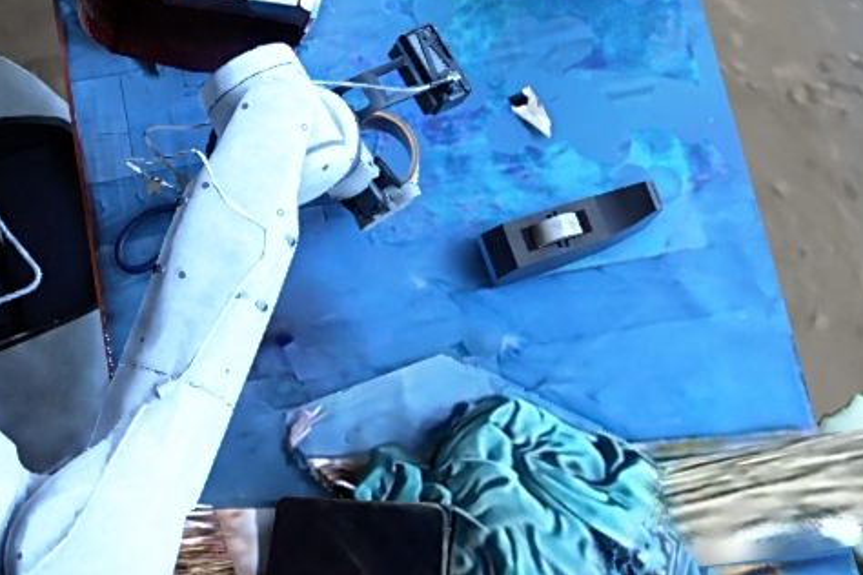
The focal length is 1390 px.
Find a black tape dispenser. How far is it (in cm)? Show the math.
Pixel: (538, 253)
Endpoints: (486, 260), (662, 202)
Apparent size = √((662 − 486)² + (260 − 202)²) = 185 px
Actual size ≈ 16.2 cm
Distance from the camera = focal length × actual size ÷ apparent size = 1390 × 16.2 ÷ 185 = 121.7 cm
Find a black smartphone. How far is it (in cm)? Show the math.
Pixel: (350, 548)
Endpoints: (271, 541), (447, 555)
Apparent size = √((447 − 271)² + (555 − 541)²) = 177 px
Actual size ≈ 15.2 cm
Distance from the camera = focal length × actual size ÷ apparent size = 1390 × 15.2 ÷ 177 = 119.4 cm
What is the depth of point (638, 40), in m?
1.326
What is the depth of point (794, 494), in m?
1.184
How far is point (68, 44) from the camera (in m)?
1.333
